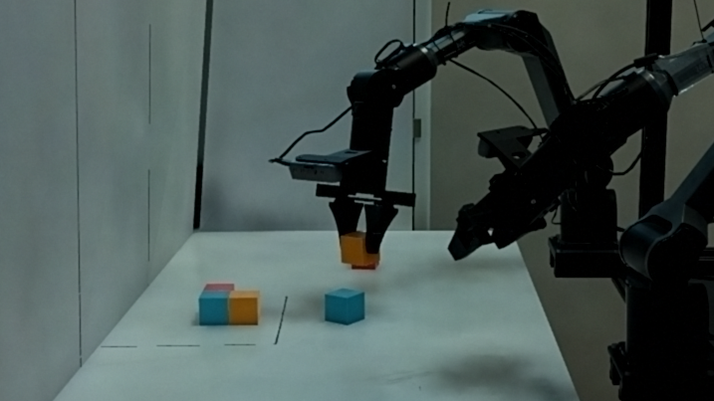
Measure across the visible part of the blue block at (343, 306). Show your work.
Physical size ~ 5.5 cm
Opposite edges: (324, 306), (364, 306)
Size in the image = 364 - 324 = 40 px
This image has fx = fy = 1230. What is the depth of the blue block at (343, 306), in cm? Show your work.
Depth = focal length * physical size / size in the image = 1230 * 5.5 / 40 = 169.1 cm
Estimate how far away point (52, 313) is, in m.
1.379
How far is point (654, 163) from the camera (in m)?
1.705
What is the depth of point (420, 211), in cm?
234.5
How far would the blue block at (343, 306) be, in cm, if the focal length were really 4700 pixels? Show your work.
Depth = focal length * physical size / size in the image = 4700 * 5.5 / 40 = 646.2 cm
